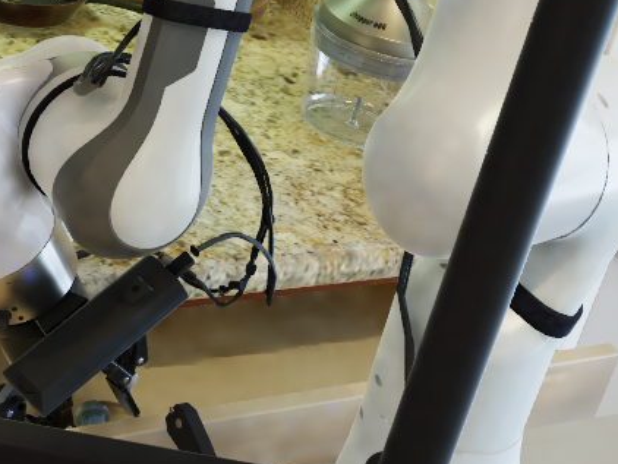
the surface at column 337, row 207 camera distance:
157.0 centimetres.
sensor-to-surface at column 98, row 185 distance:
105.4 centimetres.
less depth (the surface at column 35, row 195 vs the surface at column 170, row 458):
The surface at column 170, row 458.
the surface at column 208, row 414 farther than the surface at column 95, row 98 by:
20.6 centimetres.
